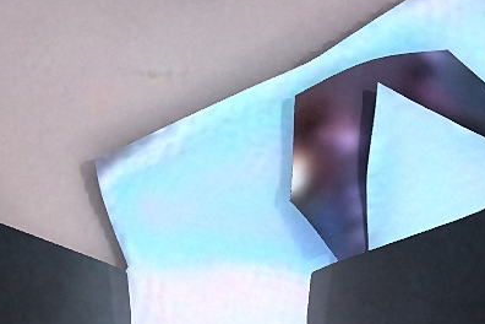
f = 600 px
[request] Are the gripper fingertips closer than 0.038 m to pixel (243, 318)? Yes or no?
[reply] No.
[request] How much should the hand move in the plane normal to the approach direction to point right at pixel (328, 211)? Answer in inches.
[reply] It's 1.3 in right and 1.1 in down in the gripper's frame.
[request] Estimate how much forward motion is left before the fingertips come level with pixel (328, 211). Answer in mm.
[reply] I'd say 71 mm.
